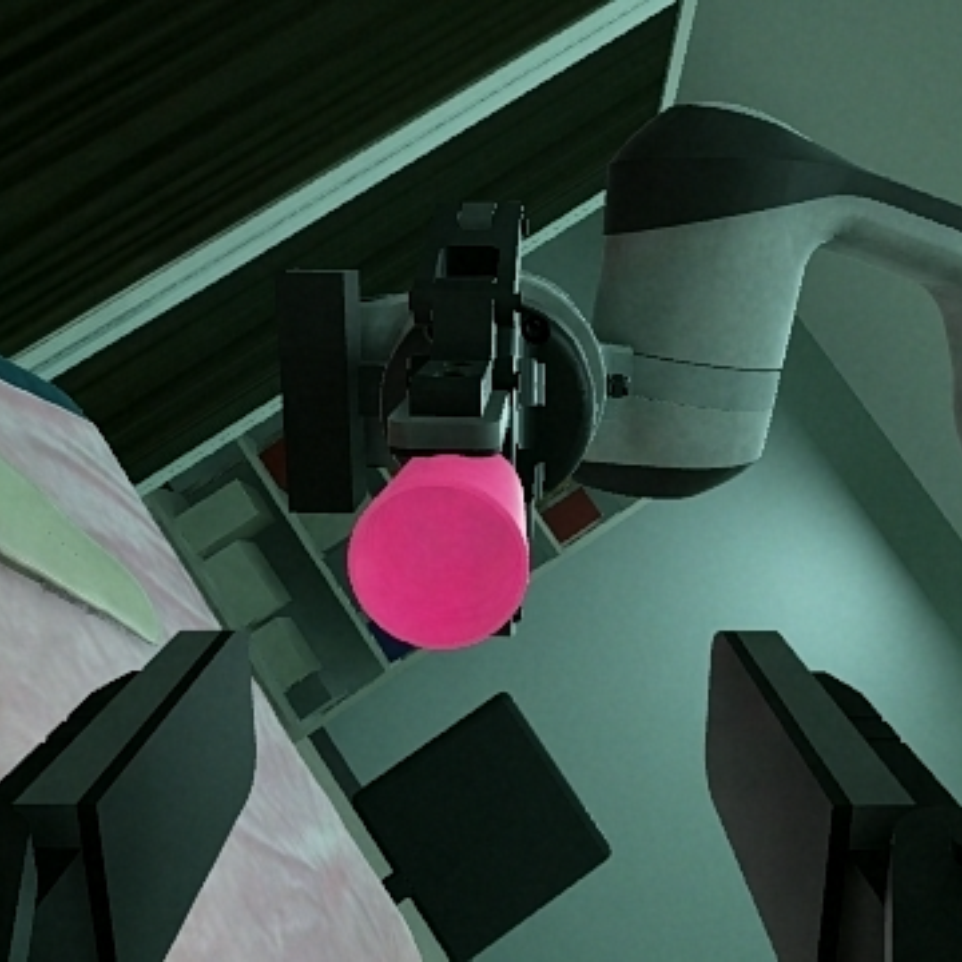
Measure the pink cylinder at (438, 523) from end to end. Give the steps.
Real span ≈ 3.5 cm
Edge pixels: (438, 454), (438, 649)
Span in the image = 649 − 454 = 195 px
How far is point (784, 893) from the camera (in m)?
0.077
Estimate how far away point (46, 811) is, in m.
0.066
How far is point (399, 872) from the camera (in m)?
1.594
